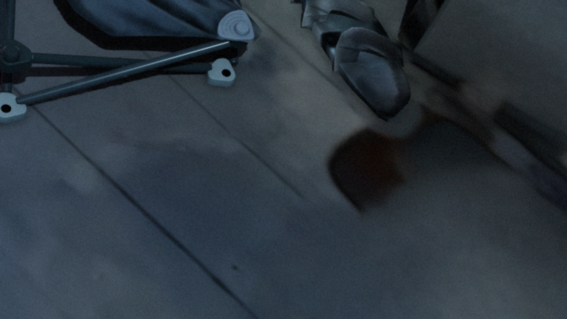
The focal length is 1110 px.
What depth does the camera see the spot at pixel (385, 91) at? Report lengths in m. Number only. 1.78
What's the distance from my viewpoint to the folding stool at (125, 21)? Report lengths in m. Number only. 1.60
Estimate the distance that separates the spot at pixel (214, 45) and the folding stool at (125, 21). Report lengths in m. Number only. 0.13
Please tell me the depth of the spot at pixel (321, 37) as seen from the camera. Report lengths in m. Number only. 1.80
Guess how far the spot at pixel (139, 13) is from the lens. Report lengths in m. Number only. 1.60
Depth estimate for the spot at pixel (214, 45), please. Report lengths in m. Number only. 1.61
